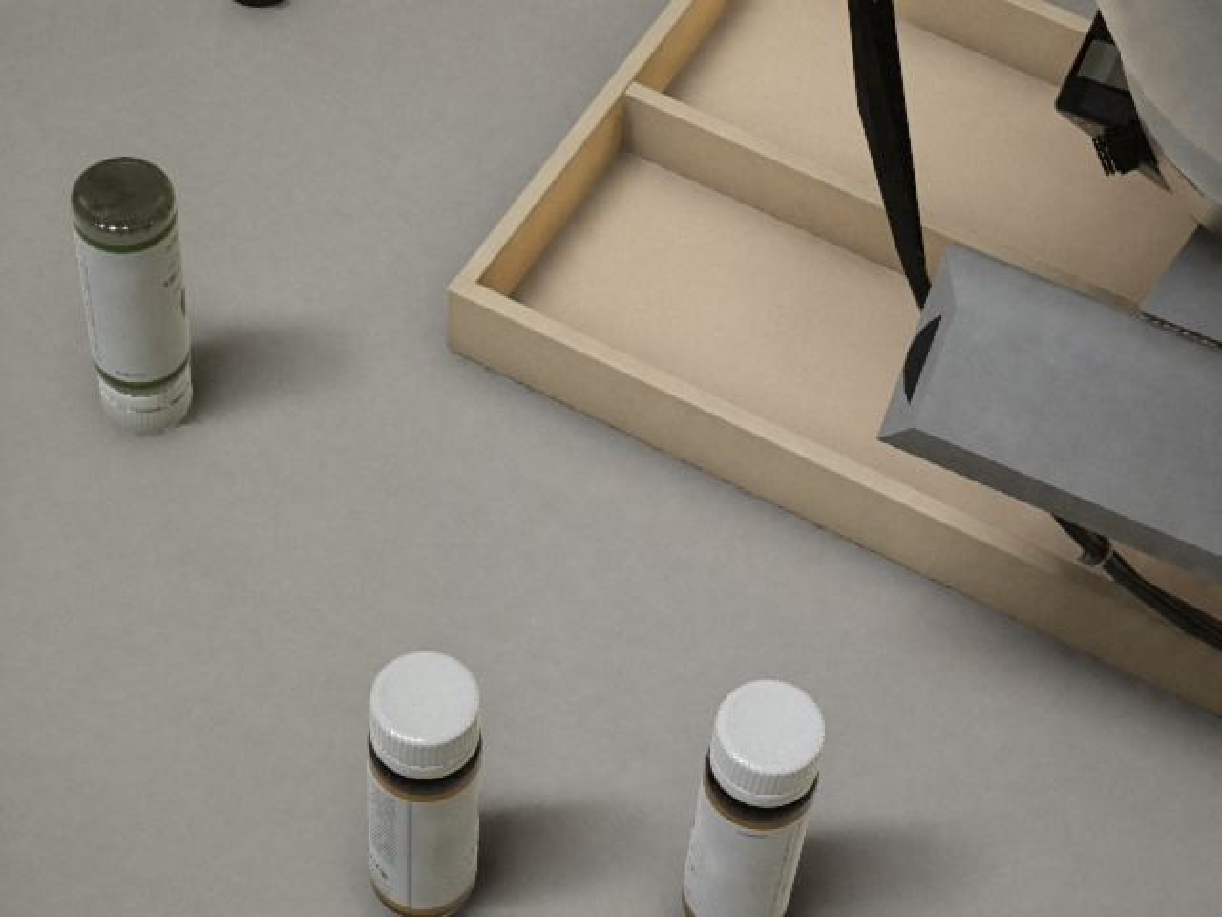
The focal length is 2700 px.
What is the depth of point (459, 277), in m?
0.681
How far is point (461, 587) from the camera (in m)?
0.658
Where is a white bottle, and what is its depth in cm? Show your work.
Location: (417, 851)
Edge pixels: (368, 822), (479, 822)
Span in the image = 479 - 368 = 111 px
True span ~ 2.4 cm
Distance from the camera = focal length * true span / span in the image = 2700 * 2.4 / 111 = 58.4 cm
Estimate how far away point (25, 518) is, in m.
0.662
